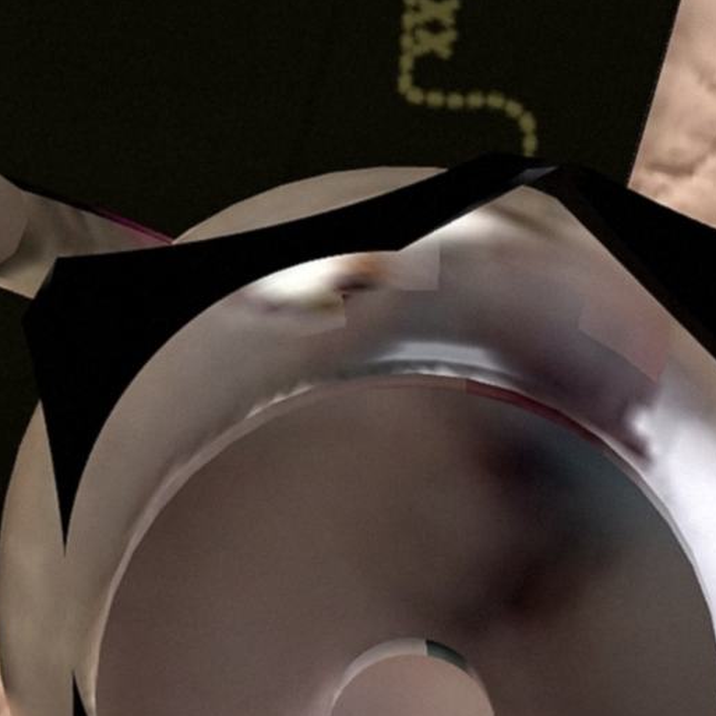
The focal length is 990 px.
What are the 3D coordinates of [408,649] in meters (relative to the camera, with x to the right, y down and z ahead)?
(0.003, 0.019, 0.065)

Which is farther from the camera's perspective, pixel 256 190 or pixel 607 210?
pixel 256 190

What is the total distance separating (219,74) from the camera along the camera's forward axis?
0.188 m

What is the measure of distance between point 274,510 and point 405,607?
0.011 m

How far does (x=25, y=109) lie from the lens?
0.185 m

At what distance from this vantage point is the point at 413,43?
19.0cm

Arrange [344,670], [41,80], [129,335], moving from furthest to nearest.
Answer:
[41,80], [344,670], [129,335]

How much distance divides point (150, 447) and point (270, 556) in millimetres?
13

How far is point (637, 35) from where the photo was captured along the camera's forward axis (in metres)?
0.193

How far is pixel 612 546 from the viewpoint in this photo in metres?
0.069

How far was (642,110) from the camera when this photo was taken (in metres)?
0.194

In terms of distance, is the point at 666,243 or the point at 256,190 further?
the point at 256,190

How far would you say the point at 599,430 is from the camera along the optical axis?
73mm

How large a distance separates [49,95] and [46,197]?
0.108 meters

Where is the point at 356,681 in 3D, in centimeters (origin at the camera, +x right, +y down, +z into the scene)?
(0.0, 2.1, 6.5)

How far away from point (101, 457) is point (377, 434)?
0.023 meters

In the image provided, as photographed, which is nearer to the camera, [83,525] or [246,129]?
[83,525]

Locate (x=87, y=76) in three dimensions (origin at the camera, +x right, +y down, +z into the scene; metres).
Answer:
(-0.051, -0.053, 0.185)

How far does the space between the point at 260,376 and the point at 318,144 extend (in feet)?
0.408

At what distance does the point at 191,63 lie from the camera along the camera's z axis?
0.613 feet

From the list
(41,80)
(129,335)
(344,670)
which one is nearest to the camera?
(129,335)

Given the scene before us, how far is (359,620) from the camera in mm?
68
